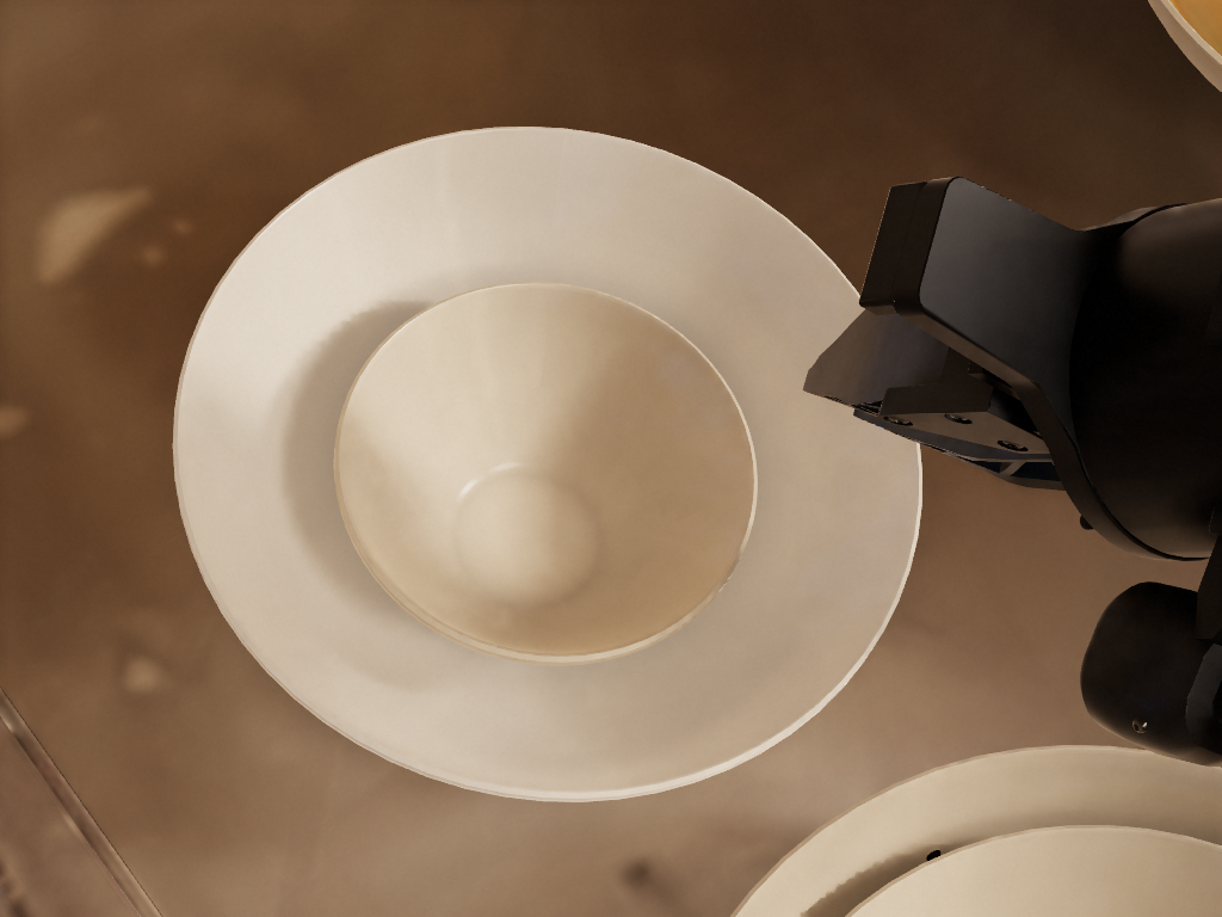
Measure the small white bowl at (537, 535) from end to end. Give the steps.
True span ≈ 10.0 cm
Opposite edges: (334, 474), (756, 474)
Span in pixels = 756 − 334 = 422 px
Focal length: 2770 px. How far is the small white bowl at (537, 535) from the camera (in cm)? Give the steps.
Depth = focal length × true span / span in pixels = 2770 × 10.0 / 422 = 65.6 cm
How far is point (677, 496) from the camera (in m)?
0.68
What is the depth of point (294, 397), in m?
0.67
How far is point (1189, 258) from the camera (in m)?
0.49
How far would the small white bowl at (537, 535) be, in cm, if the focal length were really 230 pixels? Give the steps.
Depth = focal length × true span / span in pixels = 230 × 10.0 / 422 = 5.5 cm
